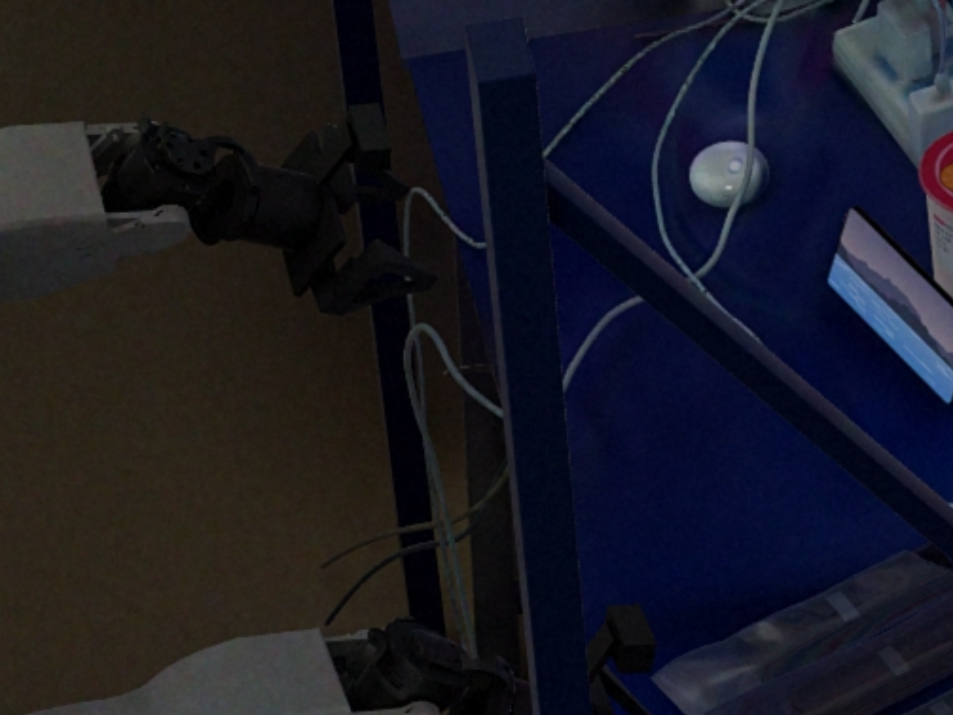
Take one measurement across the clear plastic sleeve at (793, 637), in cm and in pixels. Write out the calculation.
Real size ≈ 21.3 cm
Opposite edges: (676, 705), (928, 561)
Size in the image = sqrt((928 - 676)^2 + (705 - 561)^2) = 290 px
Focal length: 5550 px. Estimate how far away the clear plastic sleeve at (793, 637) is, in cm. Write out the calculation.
Distance = focal length * real size / size in the image = 5550 * 21.3 / 290 = 407.6 cm
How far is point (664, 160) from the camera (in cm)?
427.2
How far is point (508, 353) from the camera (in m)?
2.913
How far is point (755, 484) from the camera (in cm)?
405.4
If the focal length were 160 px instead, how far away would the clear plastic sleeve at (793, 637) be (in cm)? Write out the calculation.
Distance = focal length * real size / size in the image = 160 * 21.3 / 290 = 11.8 cm
